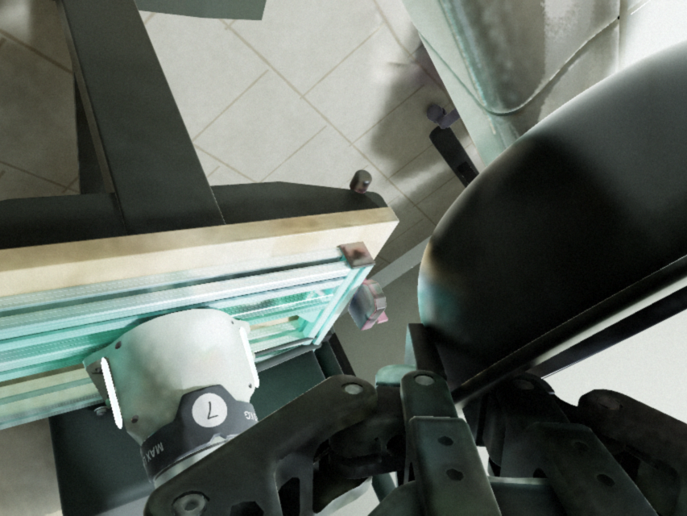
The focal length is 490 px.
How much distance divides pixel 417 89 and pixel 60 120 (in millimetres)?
1016

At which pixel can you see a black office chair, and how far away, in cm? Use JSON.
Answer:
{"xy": [450, 118], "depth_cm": 159.1}

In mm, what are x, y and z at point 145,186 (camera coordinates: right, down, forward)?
(-225, -81, 549)

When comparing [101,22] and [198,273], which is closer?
[198,273]

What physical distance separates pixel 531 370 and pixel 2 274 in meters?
0.434

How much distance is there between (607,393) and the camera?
0.119 meters

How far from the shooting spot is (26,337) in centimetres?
44.9

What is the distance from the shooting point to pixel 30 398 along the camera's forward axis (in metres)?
0.565

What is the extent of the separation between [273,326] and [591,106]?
0.668 m

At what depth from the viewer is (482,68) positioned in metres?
0.156

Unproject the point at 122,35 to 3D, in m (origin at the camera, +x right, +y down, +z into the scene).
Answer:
(-0.324, -0.324, 0.704)

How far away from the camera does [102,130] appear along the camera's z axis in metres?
0.578

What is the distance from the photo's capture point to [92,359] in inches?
19.82

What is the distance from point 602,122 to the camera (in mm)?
110

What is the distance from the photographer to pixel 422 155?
1857 millimetres

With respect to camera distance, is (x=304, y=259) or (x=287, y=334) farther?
(x=287, y=334)

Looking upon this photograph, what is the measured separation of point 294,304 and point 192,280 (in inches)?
5.80

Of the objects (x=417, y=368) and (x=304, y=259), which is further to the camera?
(x=304, y=259)
